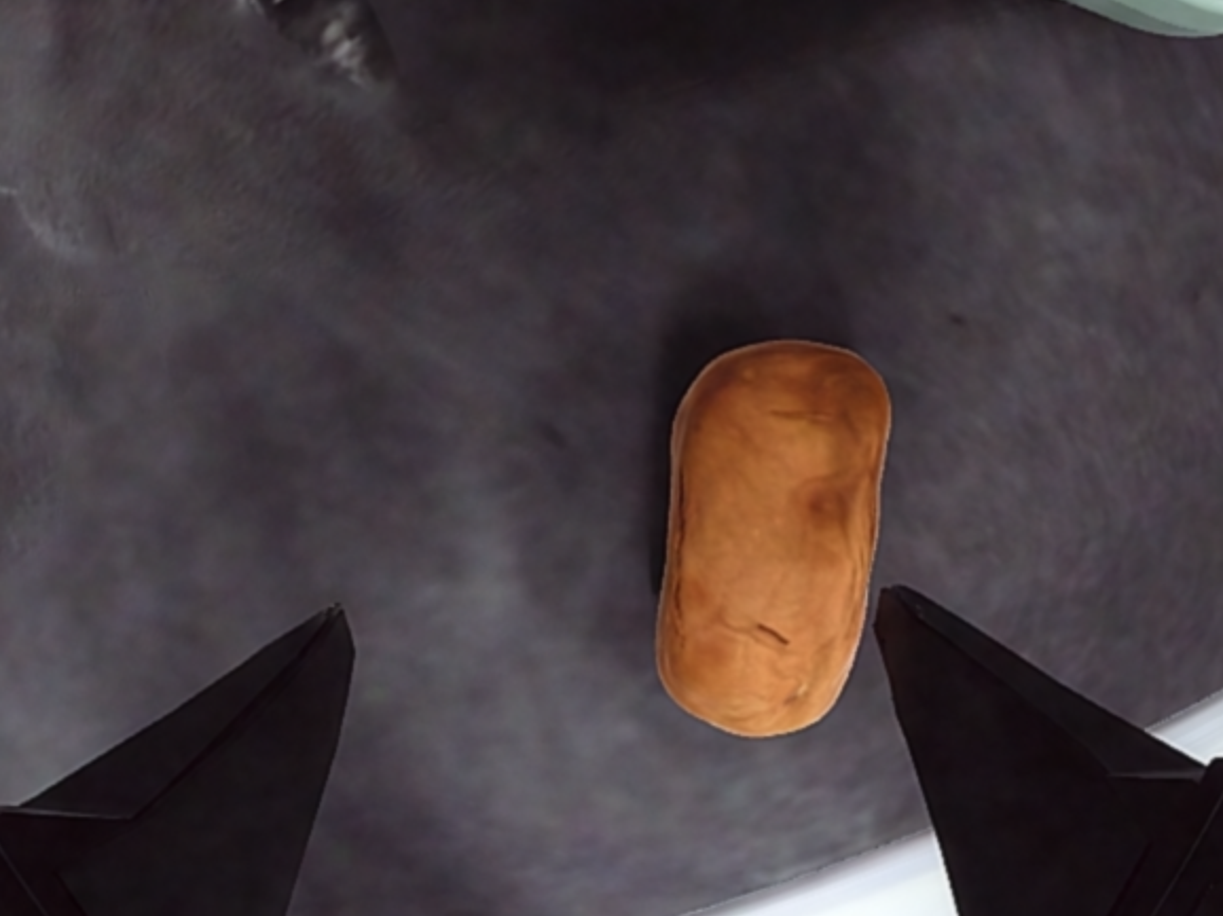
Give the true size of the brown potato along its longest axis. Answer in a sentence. I'd say 0.090m.
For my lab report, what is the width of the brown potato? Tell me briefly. Looks like 0.044m.
